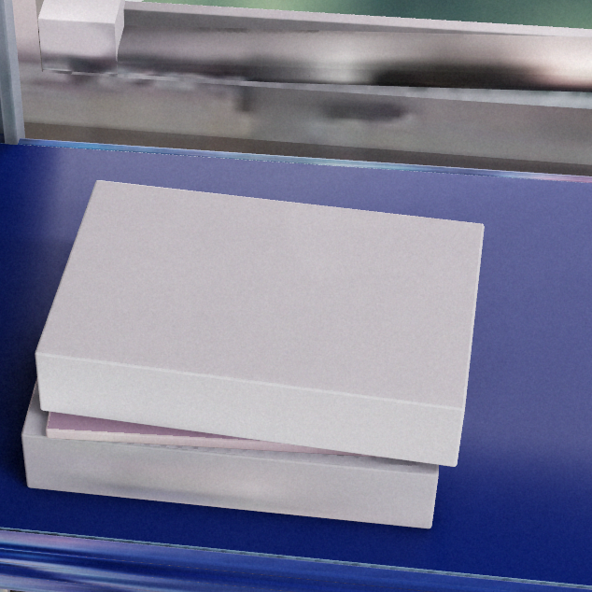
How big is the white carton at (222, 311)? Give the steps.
True size ≈ 24.9 cm
Edges: (57, 289), (471, 345)
Apparent size = √((471 − 57)² + (345 − 289)²) = 418 px
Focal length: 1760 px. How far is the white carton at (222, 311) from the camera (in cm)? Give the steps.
Depth = focal length × true size ÷ apparent size = 1760 × 24.9 ÷ 418 = 104.8 cm
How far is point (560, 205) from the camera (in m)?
1.273
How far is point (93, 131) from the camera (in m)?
1.600
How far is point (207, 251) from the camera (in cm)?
108.8
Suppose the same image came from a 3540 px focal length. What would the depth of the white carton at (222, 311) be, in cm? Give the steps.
Depth = focal length × true size ÷ apparent size = 3540 × 24.9 ÷ 418 = 210.9 cm
